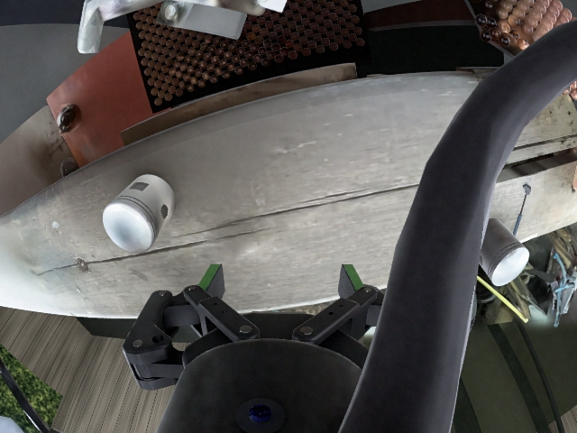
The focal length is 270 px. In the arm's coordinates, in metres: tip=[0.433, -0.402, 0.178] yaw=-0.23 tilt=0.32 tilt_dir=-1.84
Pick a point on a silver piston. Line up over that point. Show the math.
Silver piston: pixel (137, 201)
Where the gripper would land: (285, 200)
Gap right in the image ~ -0.150 m
Gap up in the image ~ 0.032 m
Image right, in the arm's axes = (cos(yaw), sin(yaw)) = (cos(-0.23), sin(-0.23)) = (0.974, -0.228)
Image up, in the arm's axes = (-sin(yaw), cos(yaw)) = (0.228, 0.974)
Move = gap right * image right + gap up * image up = -0.150 * (0.974, -0.228) + 0.032 * (0.228, 0.974) = (-0.139, 0.065) m
New position = tip + move = (0.433, -0.402) + (-0.139, 0.065) = (0.294, -0.337) m
Distance to move = sqrt((-0.139)**2 + 0.065**2) = 0.153 m
Already lined up (within 0.02 m)? 0.153 >= 0.02, so no
